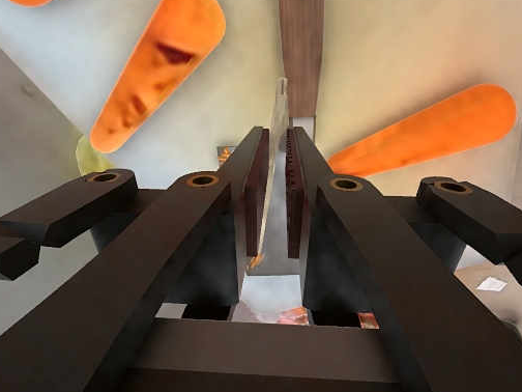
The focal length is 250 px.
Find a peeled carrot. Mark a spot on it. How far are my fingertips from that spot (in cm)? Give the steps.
Where the fingertips would meet: at (277, 150), depth ~ 12.4 cm
Peeled carrot: at (396, 146), depth ~ 20.1 cm
Ahead = object depth - fingertip depth = 20.1 - 12.4 = 7.7 cm
Right of the fingertips ~ 9.8 cm
Down from the fingertips ~ -1.9 cm
Total distance = sqrt(ahead**2 + right**2 + down**2) = sqrt(7.7**2 + 9.8**2 + (-1.9)**2) = 12.6 cm
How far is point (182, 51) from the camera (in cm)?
15.5
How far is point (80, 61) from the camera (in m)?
0.191
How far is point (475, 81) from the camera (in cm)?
20.0
